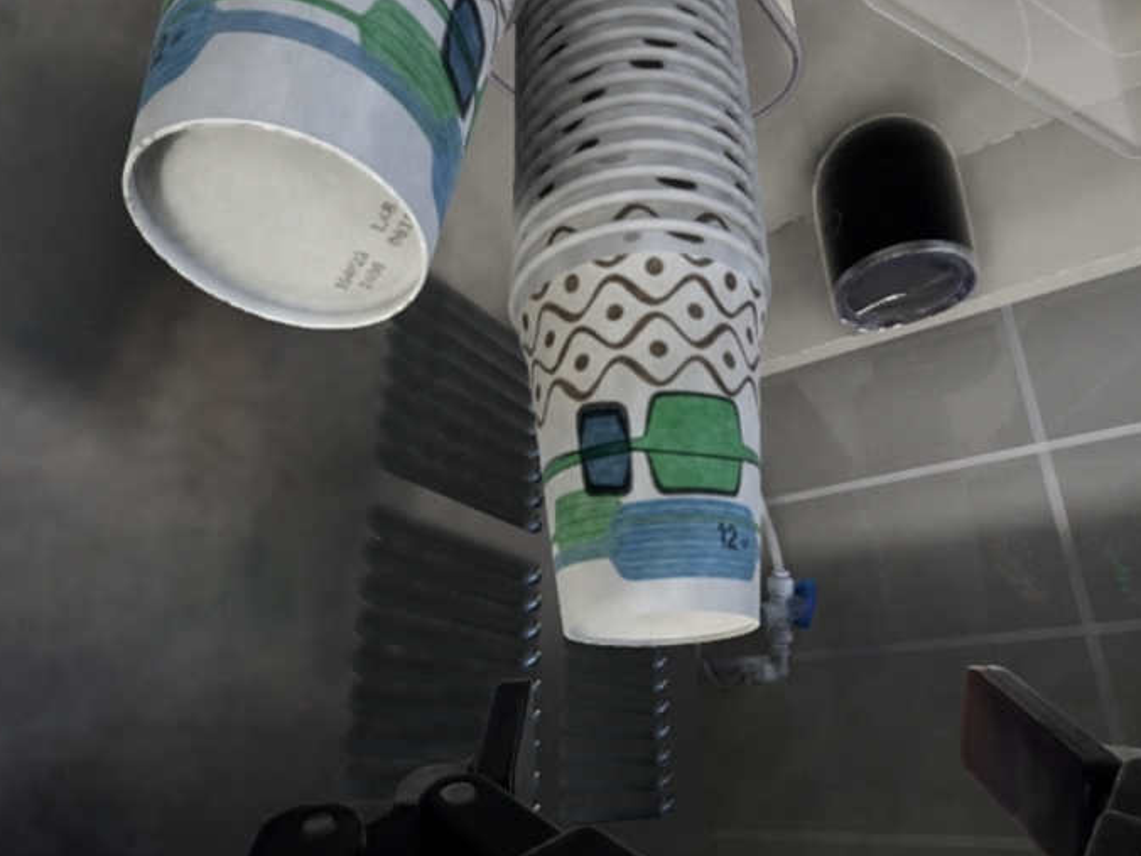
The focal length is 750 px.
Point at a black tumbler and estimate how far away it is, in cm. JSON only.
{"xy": [912, 173], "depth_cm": 43.2}
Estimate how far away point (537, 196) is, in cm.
24.5
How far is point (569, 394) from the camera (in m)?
0.217
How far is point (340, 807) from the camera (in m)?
0.104
